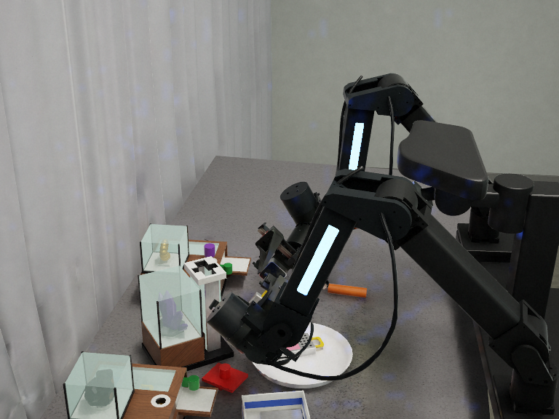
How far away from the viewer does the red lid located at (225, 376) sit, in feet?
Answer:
About 4.4 feet
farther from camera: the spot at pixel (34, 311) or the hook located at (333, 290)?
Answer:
The hook located at (333, 290)
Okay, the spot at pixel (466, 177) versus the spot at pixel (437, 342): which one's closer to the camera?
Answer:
The spot at pixel (466, 177)
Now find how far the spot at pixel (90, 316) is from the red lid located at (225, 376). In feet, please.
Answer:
About 1.1 feet
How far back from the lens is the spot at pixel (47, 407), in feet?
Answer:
About 4.3 feet
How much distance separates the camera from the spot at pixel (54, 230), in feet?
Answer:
About 4.4 feet
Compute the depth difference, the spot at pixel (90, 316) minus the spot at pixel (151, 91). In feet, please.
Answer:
About -0.8 feet
